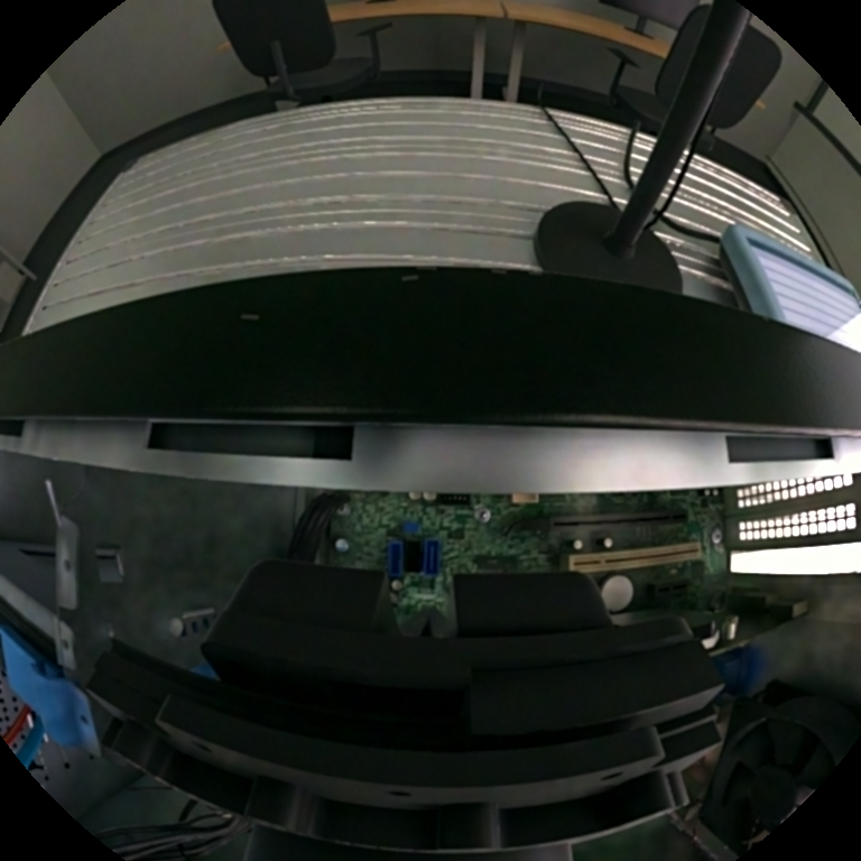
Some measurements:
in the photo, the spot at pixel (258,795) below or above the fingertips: below
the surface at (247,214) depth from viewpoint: 28.2 cm
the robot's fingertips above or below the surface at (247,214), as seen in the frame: below
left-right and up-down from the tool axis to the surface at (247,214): 18.8 cm left and 21.8 cm up
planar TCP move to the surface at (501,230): 5.1 cm right and 18.1 cm up
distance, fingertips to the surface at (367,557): 4.9 cm
